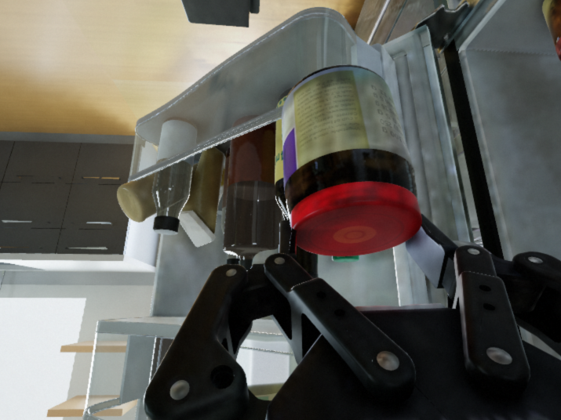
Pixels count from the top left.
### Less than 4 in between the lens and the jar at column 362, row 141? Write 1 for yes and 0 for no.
0

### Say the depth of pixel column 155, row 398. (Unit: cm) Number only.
7.0

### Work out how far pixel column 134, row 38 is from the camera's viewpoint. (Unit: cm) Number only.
136.7

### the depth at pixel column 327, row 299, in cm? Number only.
9.3

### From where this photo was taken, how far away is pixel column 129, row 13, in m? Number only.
1.252

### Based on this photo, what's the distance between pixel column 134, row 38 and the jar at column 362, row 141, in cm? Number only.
160.6

